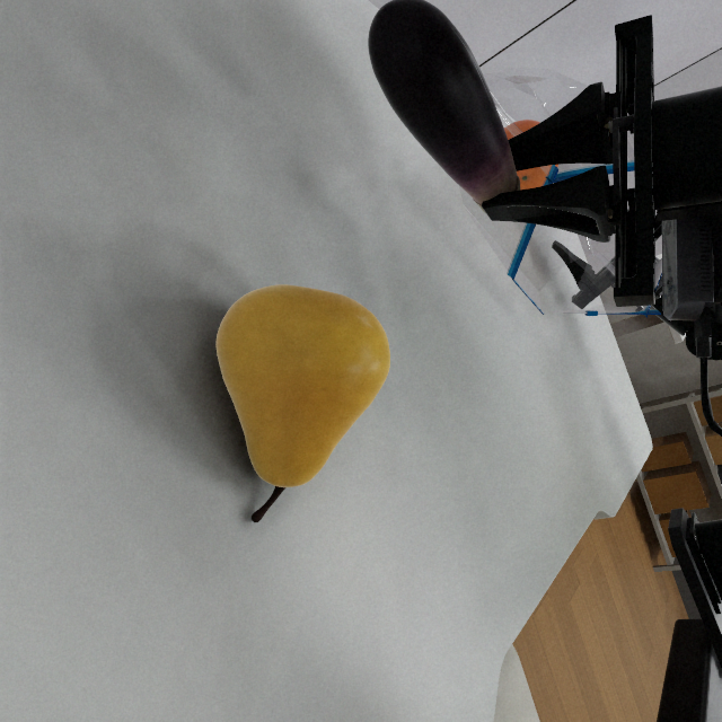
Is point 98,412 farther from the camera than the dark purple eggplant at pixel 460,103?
No
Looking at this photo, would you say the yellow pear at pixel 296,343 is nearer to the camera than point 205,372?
Yes
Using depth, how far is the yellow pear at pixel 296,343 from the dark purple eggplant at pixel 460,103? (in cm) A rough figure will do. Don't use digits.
Fifteen centimetres
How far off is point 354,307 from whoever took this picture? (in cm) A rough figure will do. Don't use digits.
Twenty-two centimetres
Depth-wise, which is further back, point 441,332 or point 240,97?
Point 441,332
